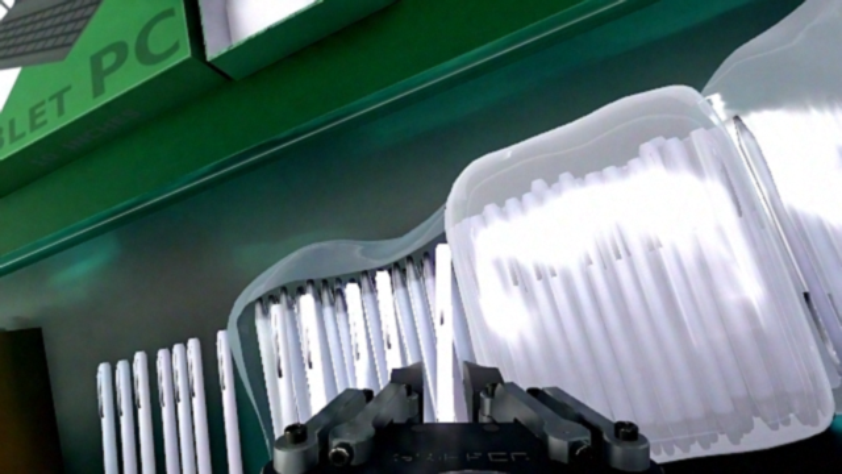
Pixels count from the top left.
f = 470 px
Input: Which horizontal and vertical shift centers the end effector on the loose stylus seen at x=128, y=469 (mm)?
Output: Roughly 218 millimeters to the left and 106 millimeters down.
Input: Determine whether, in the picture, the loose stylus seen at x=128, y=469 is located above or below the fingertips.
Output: In the picture, the loose stylus seen at x=128, y=469 is below the fingertips.
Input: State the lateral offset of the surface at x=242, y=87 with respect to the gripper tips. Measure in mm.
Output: Probably 141 millimeters to the left.
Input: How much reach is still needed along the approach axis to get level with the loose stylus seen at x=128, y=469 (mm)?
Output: Approx. 109 millimeters.
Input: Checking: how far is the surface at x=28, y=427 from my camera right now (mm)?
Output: The camera is 353 millimeters from the surface at x=28, y=427.
